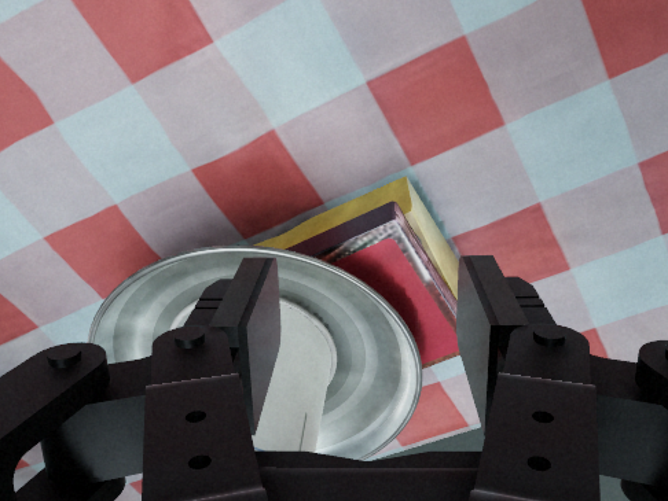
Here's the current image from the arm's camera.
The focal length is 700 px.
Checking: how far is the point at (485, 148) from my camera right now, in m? The depth is 0.280 metres.
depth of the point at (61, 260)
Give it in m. It's 0.322 metres away.
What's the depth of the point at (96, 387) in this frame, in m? It's 0.107 metres away.
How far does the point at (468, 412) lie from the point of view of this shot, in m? Maybe 0.375 metres.
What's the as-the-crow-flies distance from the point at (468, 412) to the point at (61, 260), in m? About 0.219 metres, straight-line.
